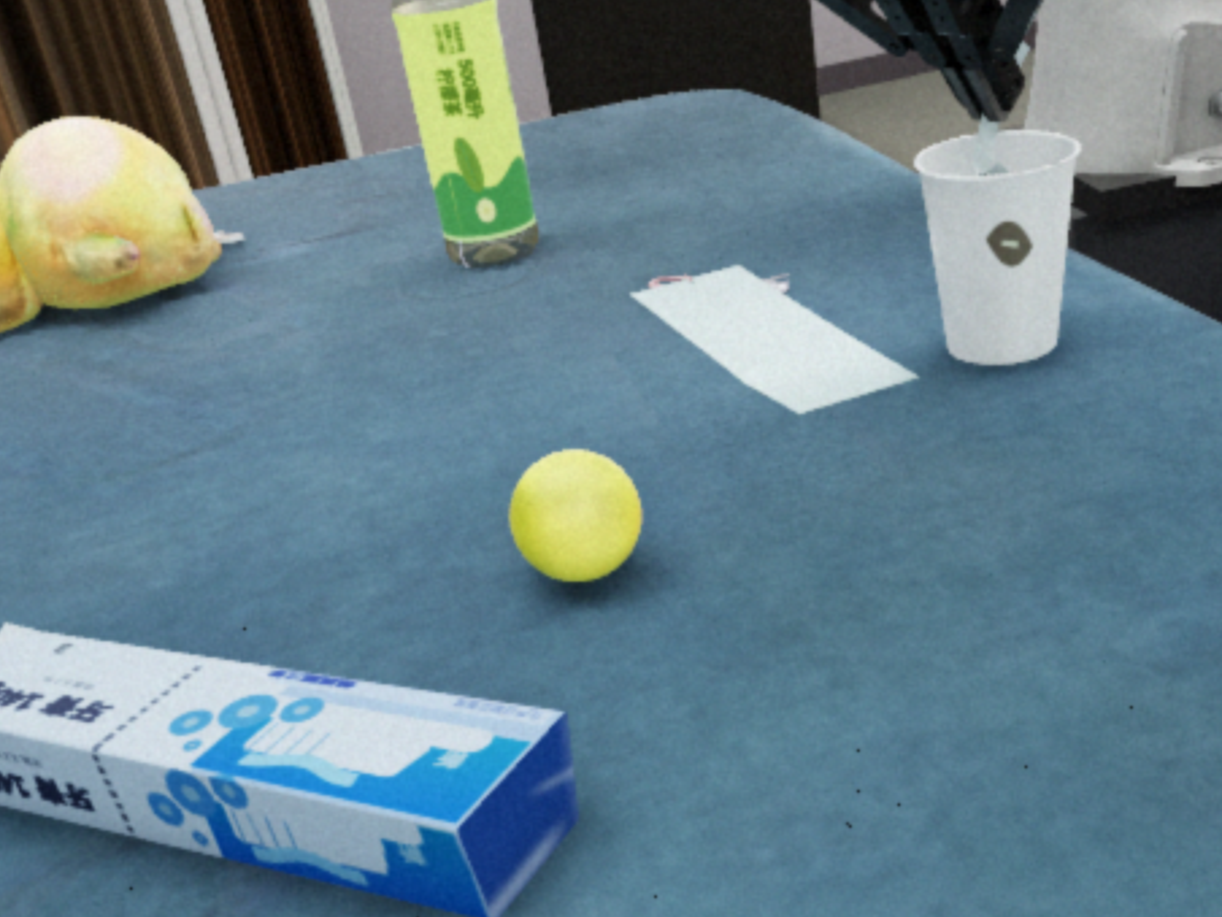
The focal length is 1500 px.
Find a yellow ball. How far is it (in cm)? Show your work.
Location: (574, 520)
Opposite edges: (508, 515), (640, 515)
Apparent size = 640 - 508 = 132 px
Real size ≈ 5.0 cm
Distance from the camera = focal length · real size / apparent size = 1500 · 5.0 / 132 = 56.8 cm
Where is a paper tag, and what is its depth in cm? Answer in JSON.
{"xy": [807, 344], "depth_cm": 77.3}
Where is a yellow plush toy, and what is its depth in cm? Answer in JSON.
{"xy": [106, 193], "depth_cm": 93.6}
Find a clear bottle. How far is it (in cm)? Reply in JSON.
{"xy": [442, 20], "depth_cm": 87.7}
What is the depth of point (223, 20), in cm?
178.1
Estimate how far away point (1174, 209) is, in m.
0.911
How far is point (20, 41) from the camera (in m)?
1.547
